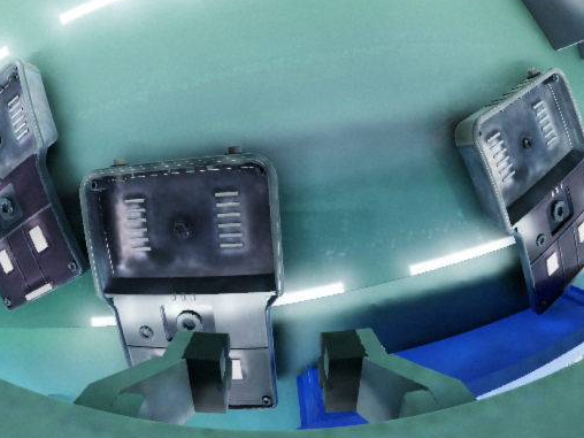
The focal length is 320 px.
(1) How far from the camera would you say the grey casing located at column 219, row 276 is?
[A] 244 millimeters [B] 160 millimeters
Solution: B
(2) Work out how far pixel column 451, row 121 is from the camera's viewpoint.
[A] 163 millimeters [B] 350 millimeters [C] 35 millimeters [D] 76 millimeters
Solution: A
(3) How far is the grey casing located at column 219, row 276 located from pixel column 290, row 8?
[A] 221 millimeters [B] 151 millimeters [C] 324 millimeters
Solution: B
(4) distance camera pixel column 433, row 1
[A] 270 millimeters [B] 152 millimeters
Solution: B
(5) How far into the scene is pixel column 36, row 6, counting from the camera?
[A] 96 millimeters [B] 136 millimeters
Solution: B
